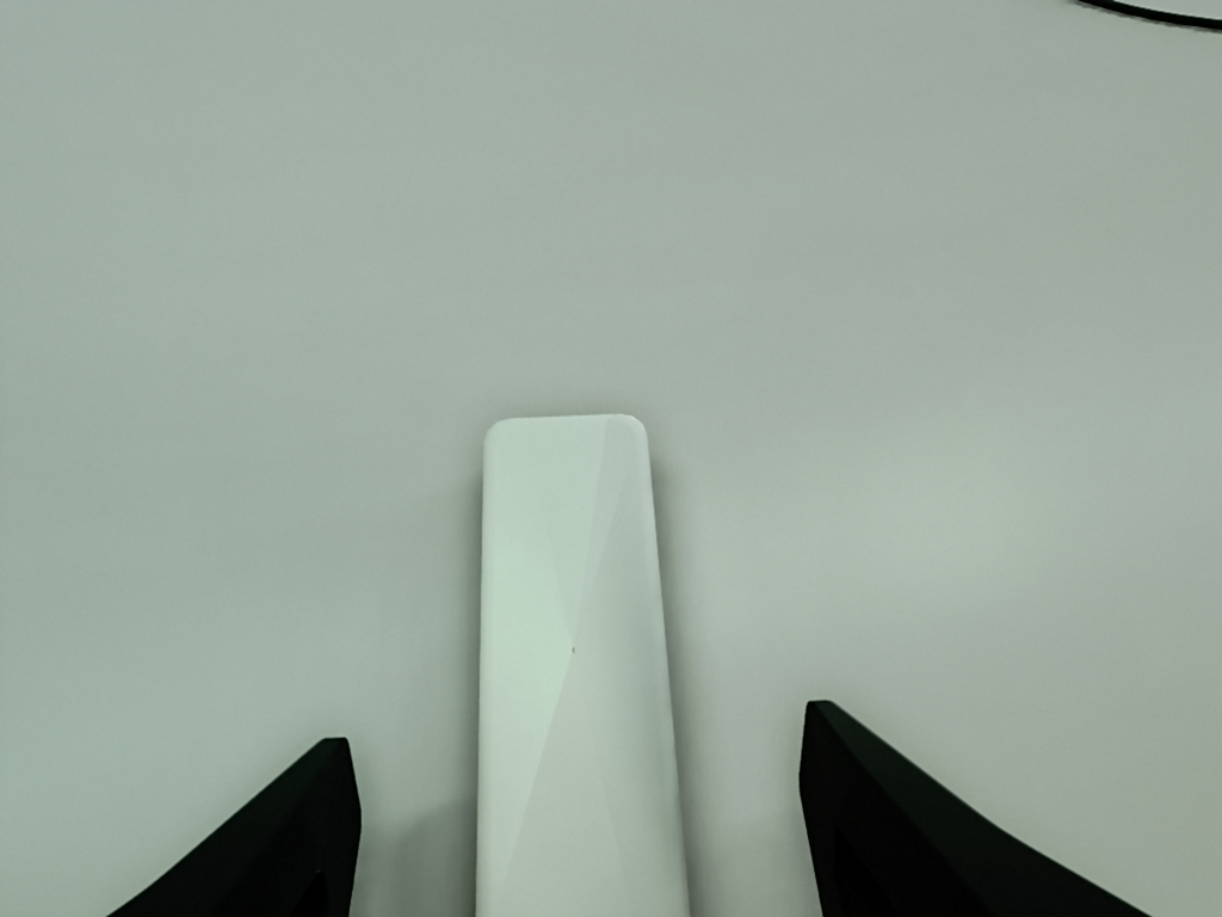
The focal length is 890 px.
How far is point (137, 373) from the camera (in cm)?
15.4
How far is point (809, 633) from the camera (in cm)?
13.2
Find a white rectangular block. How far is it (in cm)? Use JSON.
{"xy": [592, 663], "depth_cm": 11.7}
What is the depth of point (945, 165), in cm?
18.2
